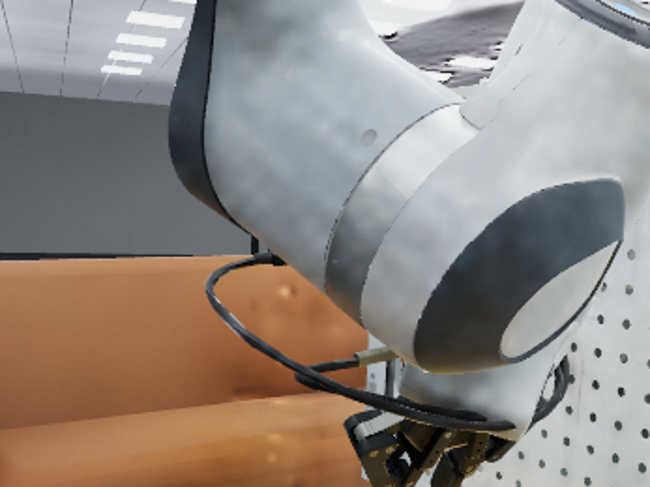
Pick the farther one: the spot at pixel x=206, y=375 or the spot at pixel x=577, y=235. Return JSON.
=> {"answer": "spot at pixel x=206, y=375"}
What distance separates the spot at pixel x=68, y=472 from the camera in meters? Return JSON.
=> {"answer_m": 1.83}
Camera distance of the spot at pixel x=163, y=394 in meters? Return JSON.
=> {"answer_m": 2.35}
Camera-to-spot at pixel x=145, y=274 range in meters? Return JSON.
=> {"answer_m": 2.38}
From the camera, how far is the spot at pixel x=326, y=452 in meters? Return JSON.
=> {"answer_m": 2.12}
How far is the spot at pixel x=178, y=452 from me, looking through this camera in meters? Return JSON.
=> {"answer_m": 1.96}
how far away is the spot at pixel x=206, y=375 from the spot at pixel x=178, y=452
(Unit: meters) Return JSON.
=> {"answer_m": 0.47}
